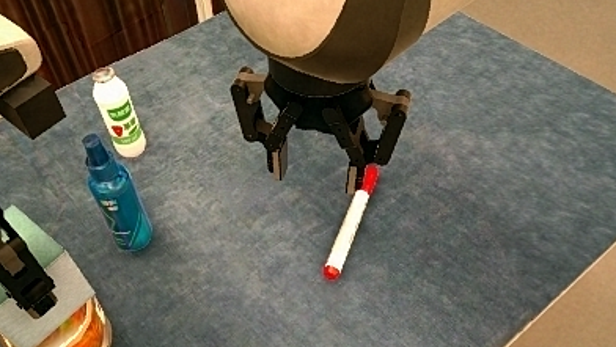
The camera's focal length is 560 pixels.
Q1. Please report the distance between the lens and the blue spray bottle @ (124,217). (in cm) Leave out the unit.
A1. 52.2

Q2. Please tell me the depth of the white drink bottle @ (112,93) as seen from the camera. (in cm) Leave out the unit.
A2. 57.6

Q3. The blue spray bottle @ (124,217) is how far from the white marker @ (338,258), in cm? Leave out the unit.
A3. 21.2

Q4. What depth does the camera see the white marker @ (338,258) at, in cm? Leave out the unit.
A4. 54.7

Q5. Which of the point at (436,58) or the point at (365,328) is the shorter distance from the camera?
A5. point at (365,328)

